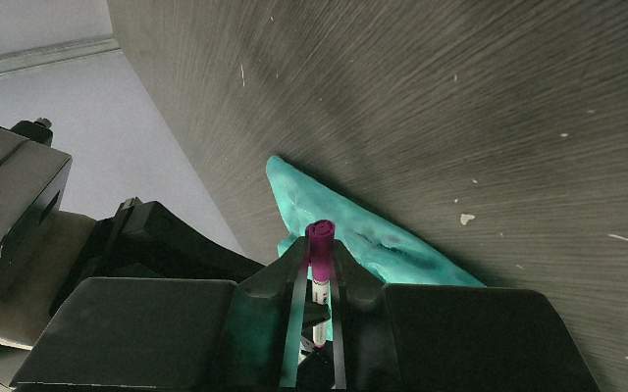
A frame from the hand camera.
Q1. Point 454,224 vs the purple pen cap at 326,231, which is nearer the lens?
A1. The purple pen cap at 326,231

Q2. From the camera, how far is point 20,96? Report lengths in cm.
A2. 59 centimetres

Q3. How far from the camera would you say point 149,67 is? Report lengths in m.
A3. 0.52 metres

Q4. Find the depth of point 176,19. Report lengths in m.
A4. 0.34 metres

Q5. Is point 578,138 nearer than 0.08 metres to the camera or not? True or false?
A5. False

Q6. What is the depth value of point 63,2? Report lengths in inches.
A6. 21 inches

